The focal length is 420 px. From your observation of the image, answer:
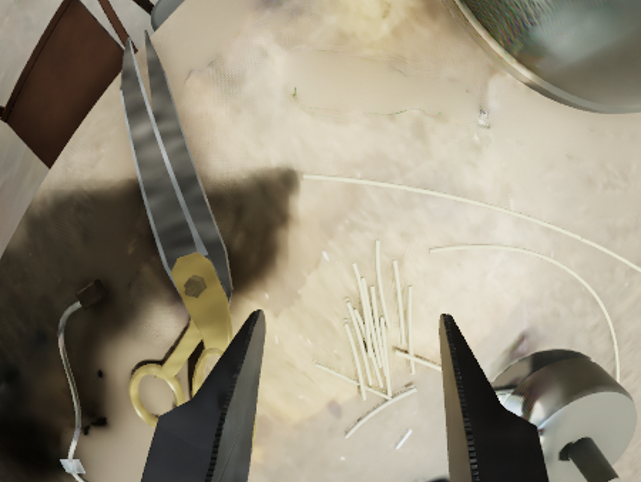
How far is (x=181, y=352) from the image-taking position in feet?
0.721

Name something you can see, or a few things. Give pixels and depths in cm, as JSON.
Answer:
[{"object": "brown chair", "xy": [67, 43], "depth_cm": 74.6}, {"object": "yellow handled scissors", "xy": [170, 218], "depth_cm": 20.0}, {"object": "charging cable", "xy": [84, 300], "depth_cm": 21.9}]

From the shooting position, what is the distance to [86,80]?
76.2 centimetres

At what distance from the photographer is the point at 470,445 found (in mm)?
62

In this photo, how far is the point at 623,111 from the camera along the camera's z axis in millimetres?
168

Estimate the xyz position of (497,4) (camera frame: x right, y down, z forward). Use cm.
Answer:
(6.8, -9.3, 13.7)

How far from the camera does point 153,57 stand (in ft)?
0.605

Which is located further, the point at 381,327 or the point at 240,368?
the point at 381,327

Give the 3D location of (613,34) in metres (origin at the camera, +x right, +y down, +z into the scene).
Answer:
(0.088, -0.062, 0.095)

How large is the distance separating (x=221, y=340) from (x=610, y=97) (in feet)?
0.716

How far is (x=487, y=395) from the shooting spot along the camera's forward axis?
0.230 feet

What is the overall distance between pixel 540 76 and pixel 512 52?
19 mm

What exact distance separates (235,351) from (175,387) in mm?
165

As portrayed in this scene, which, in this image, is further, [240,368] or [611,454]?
[611,454]

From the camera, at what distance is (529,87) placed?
181 mm

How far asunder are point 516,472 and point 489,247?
157mm

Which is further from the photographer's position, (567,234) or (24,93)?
(24,93)

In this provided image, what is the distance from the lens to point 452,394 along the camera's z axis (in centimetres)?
7.7
